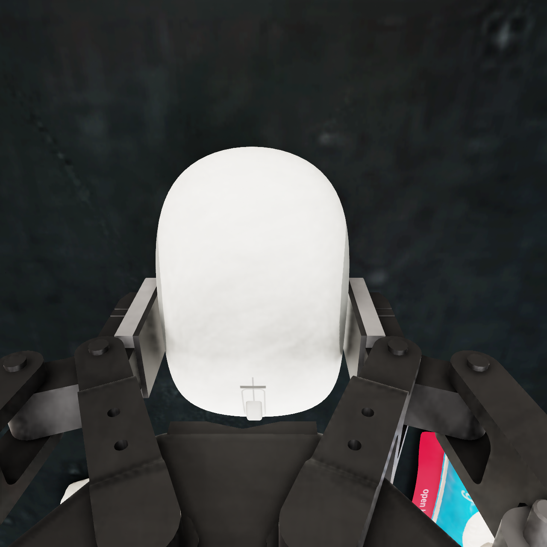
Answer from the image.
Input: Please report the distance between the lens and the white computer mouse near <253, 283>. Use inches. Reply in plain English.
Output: In this image, the depth of the white computer mouse near <253, 283> is roughly 4.9 inches.
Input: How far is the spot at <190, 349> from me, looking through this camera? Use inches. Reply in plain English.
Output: The z-distance from the camera to the spot at <190, 349> is 5.2 inches.
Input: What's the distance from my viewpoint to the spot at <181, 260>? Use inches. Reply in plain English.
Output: Along the camera's viewing axis, the spot at <181, 260> is 4.9 inches out.
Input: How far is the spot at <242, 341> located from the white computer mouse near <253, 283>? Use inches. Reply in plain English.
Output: Measured point to point, the spot at <242, 341> and the white computer mouse near <253, 283> are 0.7 inches apart.
